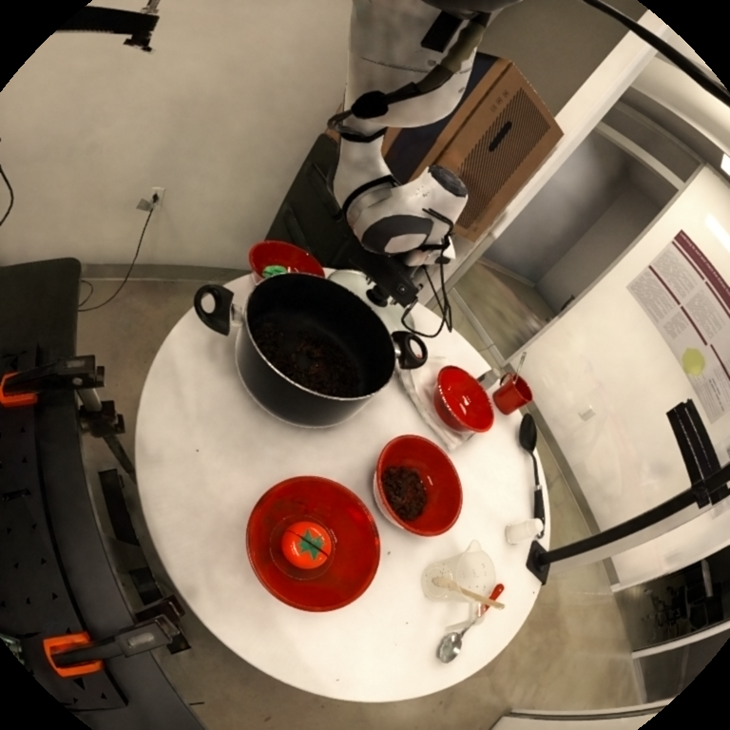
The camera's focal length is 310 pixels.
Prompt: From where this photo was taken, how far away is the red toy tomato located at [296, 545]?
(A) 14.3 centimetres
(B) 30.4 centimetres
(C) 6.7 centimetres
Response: B

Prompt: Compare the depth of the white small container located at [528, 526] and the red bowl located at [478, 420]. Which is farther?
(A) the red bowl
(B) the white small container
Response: A

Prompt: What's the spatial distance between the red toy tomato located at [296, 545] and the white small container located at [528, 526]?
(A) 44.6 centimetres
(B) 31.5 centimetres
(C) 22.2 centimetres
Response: A

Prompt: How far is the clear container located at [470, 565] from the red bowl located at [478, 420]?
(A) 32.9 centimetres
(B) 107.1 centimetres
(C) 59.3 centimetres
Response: A

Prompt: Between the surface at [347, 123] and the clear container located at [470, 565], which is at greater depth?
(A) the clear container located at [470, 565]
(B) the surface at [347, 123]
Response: A

